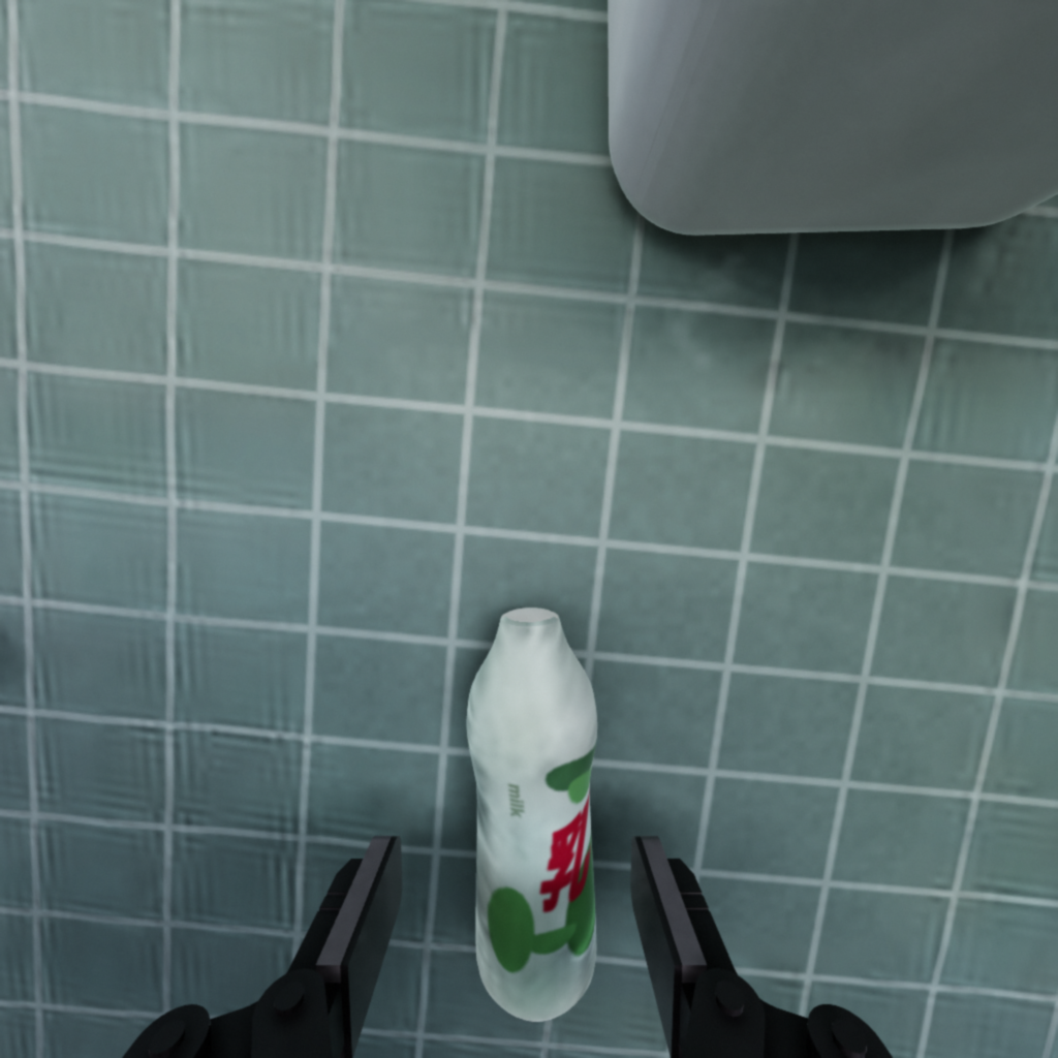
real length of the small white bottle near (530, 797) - 11.5 cm
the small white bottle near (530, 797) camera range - 12.3 cm
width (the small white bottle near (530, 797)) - 3.3 cm
